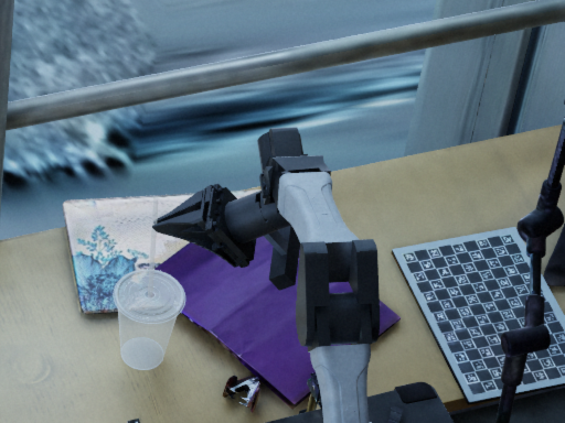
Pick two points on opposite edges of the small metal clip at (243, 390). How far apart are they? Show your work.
True span ≈ 4.8 cm
Opposite edges: (226, 385), (259, 396)
Apparent span = √((259 - 226)² + (396 - 385)²) = 35 px
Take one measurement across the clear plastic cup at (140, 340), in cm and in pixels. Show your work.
True span ≈ 6.5 cm
Opposite edges: (120, 338), (167, 345)
Apparent span = √((167 - 120)² + (345 - 338)²) = 48 px
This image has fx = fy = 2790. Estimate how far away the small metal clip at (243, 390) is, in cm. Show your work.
Depth = focal length × true span / apparent span = 2790 × 4.8 / 35 = 382.6 cm
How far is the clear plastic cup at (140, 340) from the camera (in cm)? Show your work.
Depth = focal length × true span / apparent span = 2790 × 6.5 / 48 = 377.8 cm
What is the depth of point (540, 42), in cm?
446.1
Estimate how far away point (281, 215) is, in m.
3.502
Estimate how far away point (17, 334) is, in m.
3.865
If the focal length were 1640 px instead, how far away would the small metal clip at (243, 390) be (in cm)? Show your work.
Depth = focal length × true span / apparent span = 1640 × 4.8 / 35 = 224.9 cm
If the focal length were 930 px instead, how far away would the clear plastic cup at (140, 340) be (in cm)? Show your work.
Depth = focal length × true span / apparent span = 930 × 6.5 / 48 = 125.9 cm
